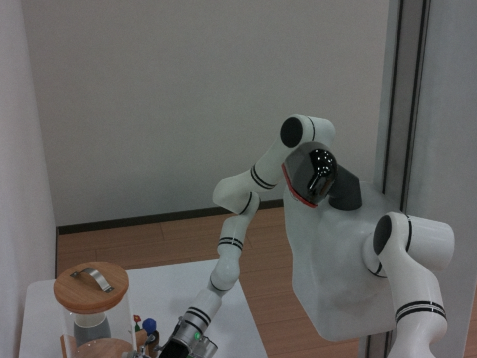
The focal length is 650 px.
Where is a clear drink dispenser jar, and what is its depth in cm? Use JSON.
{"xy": [98, 339], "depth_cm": 132.5}
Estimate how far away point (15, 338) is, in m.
1.72
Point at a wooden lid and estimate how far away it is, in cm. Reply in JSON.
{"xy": [87, 280], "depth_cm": 135.4}
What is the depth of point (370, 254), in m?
1.11
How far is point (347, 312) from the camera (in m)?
1.26
